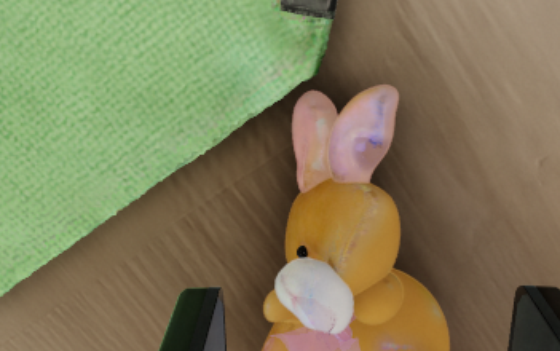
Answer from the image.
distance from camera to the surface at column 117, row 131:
16.1 cm
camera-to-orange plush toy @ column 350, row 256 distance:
13.9 cm
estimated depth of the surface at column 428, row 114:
16.0 cm
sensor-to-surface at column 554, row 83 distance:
15.6 cm
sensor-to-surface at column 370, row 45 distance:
15.5 cm
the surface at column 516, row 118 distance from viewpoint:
16.0 cm
